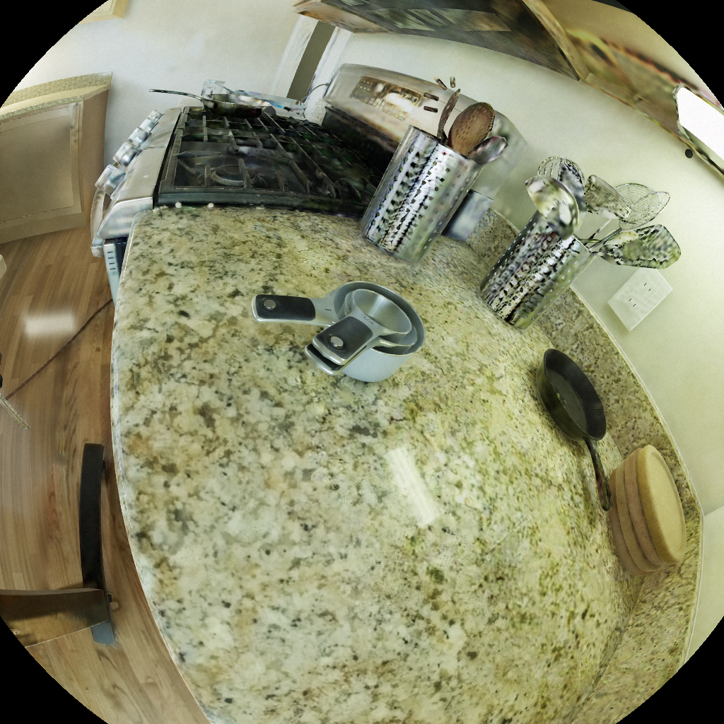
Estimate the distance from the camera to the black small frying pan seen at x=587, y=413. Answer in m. 0.393 m
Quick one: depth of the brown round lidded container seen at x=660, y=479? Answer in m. 0.269 m
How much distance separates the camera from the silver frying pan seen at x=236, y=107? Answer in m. 0.538 m
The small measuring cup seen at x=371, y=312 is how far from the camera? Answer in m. 0.289 m
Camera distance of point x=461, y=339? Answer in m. 0.367 m
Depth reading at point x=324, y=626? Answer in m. 0.134 m
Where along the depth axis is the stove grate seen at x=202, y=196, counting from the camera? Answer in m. 0.324 m
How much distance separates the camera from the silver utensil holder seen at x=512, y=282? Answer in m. 0.515 m
